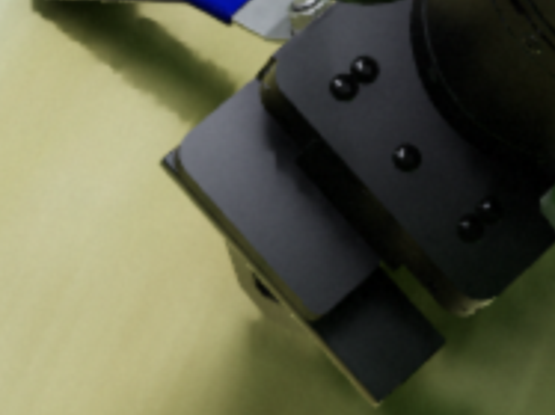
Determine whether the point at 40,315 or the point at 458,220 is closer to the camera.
Looks like the point at 458,220.
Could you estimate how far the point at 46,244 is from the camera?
Looks like 669 mm.
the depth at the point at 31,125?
That's 689 mm.
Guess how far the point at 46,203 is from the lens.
Approximately 676 mm.
